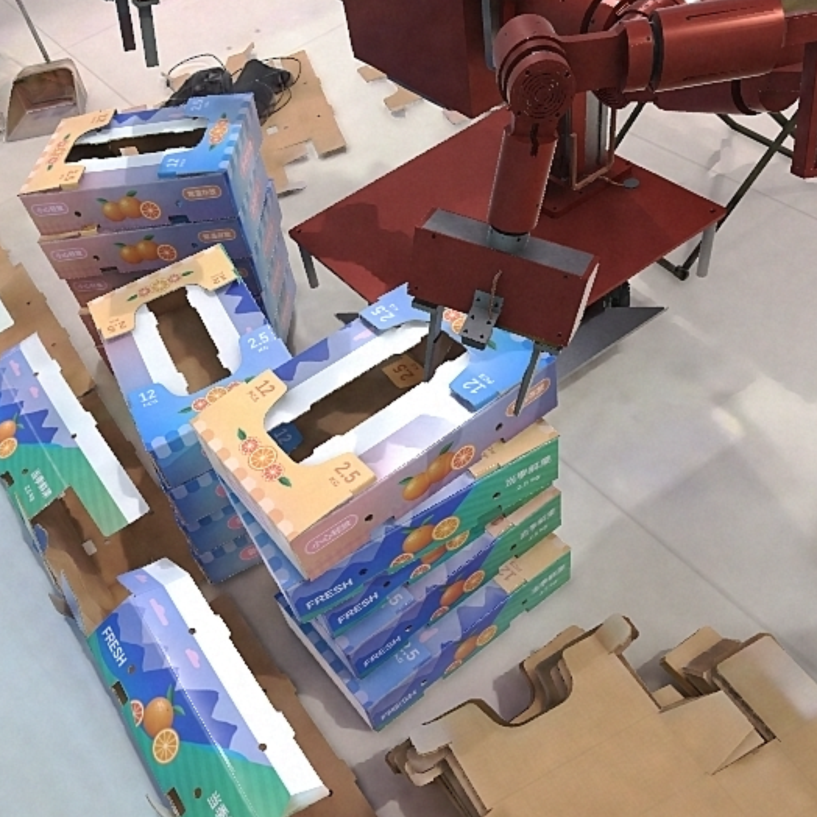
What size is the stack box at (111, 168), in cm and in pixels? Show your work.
Physical size ≈ 43.2 cm
Edges: (26, 178), (258, 152)
Size in the image = √((258 - 26)² + (178 - 152)²) = 233 px
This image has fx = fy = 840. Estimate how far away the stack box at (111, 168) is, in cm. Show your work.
Depth = focal length · physical size / size in the image = 840 · 43.2 / 233 = 155.7 cm
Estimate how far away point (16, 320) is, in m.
2.07
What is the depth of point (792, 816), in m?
0.94
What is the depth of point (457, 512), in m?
1.07
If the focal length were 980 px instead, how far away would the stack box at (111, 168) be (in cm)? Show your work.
Depth = focal length · physical size / size in the image = 980 · 43.2 / 233 = 181.7 cm
